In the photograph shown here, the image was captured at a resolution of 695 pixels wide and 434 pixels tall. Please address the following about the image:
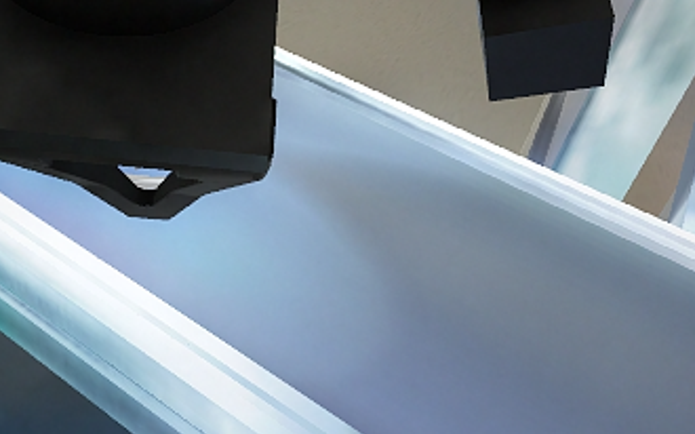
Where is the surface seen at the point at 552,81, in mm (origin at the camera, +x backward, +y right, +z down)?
(-147, 44, -29)

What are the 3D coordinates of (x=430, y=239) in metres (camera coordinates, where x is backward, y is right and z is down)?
(-0.309, 0.037, 0.010)

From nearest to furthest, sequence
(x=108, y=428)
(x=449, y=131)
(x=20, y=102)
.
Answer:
(x=20, y=102), (x=449, y=131), (x=108, y=428)

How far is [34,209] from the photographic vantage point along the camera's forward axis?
260 millimetres

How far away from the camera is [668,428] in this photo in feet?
0.832

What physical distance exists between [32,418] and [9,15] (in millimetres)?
425

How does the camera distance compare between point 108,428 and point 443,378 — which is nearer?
point 443,378

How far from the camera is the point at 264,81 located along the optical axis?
0.402 ft

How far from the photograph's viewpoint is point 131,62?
11.8cm

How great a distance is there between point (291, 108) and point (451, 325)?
0.544ft

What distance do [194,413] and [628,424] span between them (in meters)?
0.151

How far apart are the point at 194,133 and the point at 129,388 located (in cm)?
14.6

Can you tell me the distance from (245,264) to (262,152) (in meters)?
0.155

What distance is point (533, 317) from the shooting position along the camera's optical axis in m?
0.284

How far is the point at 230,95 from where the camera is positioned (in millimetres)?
119

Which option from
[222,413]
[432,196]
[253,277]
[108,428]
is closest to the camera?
[222,413]

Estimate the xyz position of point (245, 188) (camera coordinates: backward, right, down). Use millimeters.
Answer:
(-306, -47, -13)

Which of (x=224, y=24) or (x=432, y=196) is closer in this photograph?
(x=224, y=24)

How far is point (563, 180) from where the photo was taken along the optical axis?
0.374 m

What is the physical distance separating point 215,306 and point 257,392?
4.1 cm

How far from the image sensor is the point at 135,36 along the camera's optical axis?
0.397ft

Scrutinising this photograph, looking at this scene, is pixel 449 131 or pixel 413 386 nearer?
pixel 413 386

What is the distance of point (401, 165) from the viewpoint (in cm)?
35.5
